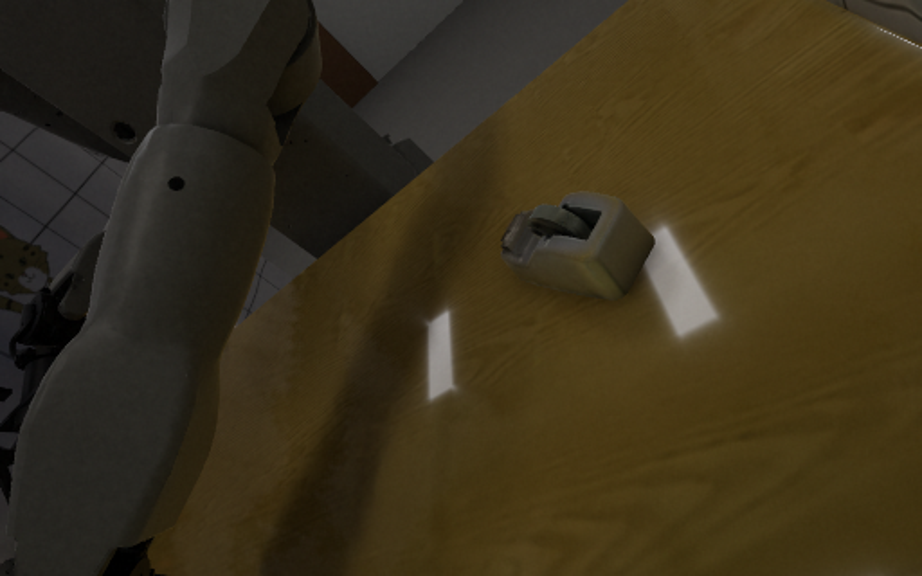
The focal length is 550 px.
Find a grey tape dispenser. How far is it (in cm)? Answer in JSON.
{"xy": [562, 254], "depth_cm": 36.2}
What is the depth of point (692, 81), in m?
0.45
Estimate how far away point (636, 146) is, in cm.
45.3
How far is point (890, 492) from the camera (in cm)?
21.9
